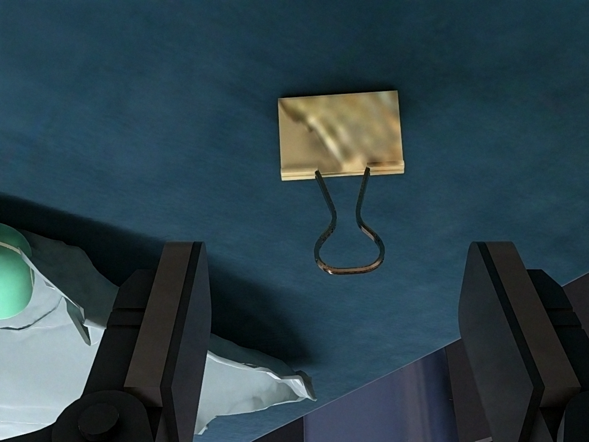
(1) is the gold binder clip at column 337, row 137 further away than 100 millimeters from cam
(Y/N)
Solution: Y
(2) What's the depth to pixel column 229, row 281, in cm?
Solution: The depth is 27.7 centimeters.
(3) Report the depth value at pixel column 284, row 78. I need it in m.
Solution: It's 0.180 meters away.
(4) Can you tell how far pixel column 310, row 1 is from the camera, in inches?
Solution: It's roughly 6.2 inches from the lens.
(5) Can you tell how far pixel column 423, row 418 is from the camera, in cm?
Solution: Close to 60.6 centimeters.
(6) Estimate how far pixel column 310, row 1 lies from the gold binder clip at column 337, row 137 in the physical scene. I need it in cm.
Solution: Close to 3.7 centimeters.
